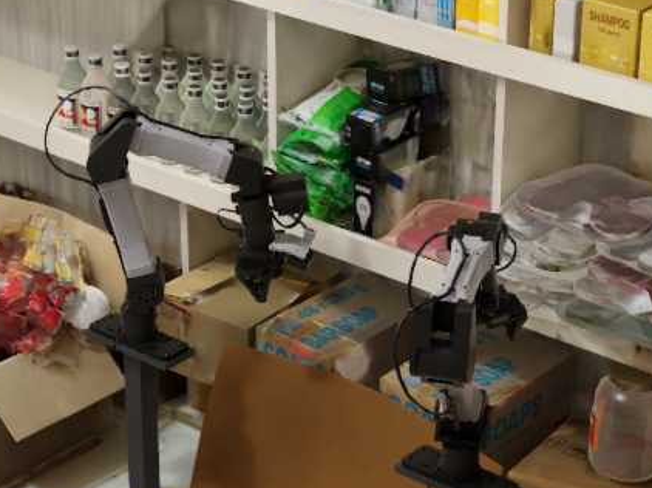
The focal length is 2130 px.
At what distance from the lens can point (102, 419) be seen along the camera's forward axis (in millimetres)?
4306

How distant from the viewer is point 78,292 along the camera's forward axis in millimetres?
4108

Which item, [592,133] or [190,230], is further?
[190,230]

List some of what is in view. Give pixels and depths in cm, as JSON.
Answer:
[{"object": "gold shampoo packaging", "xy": [618, 20], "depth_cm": 345.0}]

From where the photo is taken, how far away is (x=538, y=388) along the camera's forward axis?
3927 millimetres

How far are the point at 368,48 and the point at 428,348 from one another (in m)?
1.046

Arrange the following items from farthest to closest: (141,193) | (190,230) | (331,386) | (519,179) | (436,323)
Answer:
(141,193) > (190,230) > (331,386) > (519,179) > (436,323)

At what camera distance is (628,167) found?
379.2cm

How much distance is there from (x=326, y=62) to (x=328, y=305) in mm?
479

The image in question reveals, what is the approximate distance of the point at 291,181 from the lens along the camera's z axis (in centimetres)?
378.7

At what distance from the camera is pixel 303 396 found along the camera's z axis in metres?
3.997

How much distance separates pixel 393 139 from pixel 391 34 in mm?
308

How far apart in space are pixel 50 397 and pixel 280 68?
30.00 inches

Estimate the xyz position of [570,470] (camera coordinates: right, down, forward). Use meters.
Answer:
(0.439, 0.406, 3.808)

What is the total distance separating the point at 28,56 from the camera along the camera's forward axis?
477.7 cm

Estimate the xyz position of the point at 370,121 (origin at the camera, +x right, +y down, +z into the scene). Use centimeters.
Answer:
(8.0, -22.3, 387.2)

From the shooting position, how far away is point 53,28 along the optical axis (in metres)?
4.690

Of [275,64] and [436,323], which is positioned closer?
[436,323]
